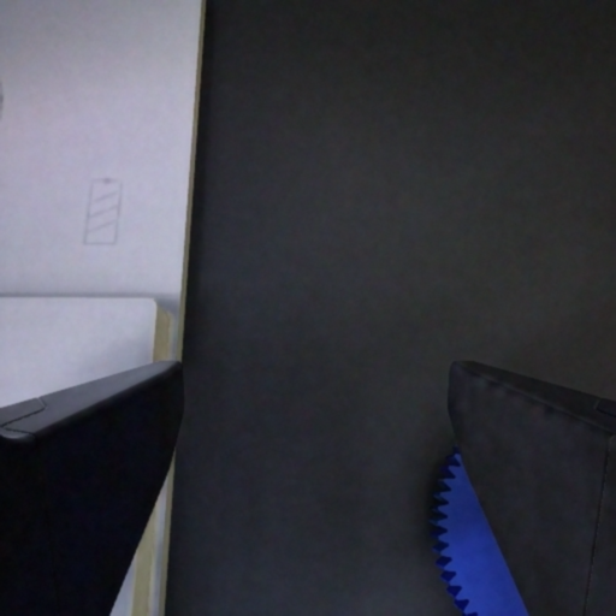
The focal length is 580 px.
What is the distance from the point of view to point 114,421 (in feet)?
0.265

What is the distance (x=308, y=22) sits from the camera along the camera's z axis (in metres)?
0.188

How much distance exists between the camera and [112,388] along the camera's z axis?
8.6 centimetres

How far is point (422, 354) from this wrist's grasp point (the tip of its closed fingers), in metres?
0.050

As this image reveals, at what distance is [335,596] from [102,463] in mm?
84

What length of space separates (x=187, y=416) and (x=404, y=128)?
10.6 cm

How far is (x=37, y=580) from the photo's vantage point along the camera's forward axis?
6.4 cm

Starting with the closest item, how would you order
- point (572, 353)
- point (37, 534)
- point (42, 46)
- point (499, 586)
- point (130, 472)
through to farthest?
1. point (37, 534)
2. point (130, 472)
3. point (499, 586)
4. point (572, 353)
5. point (42, 46)

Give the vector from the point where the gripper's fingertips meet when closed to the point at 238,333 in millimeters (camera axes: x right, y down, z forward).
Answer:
(-20, -9, 42)

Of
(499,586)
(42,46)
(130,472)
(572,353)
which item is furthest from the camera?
(42,46)

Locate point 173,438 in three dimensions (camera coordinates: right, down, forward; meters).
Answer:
(-0.025, 0.024, 0.106)

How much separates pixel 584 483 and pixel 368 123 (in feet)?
0.442

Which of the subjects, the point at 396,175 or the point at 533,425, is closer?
the point at 533,425

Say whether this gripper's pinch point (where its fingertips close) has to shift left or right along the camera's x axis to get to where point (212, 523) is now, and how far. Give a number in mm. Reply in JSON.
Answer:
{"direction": "left", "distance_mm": 25}

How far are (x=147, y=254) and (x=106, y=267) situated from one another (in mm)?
11

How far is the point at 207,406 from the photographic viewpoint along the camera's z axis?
0.496 ft

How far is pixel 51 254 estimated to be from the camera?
157mm

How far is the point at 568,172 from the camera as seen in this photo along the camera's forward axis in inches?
6.77

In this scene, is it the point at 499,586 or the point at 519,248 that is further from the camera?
the point at 519,248

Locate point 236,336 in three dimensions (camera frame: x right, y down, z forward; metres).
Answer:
(-0.019, 0.008, 0.157)

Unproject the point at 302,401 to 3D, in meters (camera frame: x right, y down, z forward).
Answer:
(-0.001, 0.024, 0.152)

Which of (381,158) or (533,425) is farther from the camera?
(381,158)

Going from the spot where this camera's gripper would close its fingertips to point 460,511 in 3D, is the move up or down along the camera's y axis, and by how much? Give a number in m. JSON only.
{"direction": "down", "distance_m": 0.031}

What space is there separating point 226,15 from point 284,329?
0.108m

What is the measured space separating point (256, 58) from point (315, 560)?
5.85 inches

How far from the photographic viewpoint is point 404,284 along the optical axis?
0.529 feet

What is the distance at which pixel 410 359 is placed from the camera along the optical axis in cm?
15.5
